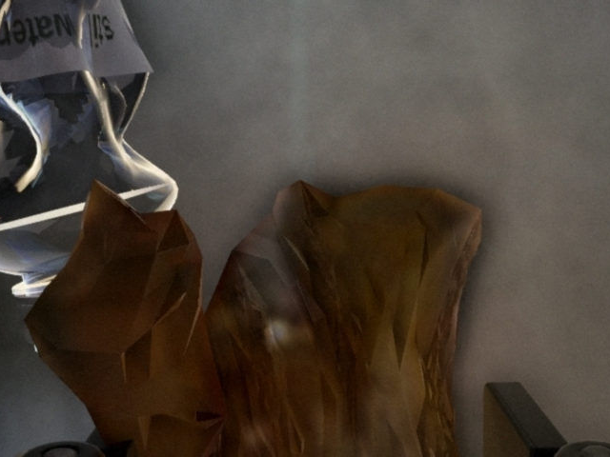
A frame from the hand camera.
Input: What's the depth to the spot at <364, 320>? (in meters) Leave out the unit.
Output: 0.175
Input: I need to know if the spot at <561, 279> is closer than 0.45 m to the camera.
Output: yes
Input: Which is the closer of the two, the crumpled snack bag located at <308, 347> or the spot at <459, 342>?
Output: crumpled snack bag located at <308, 347>
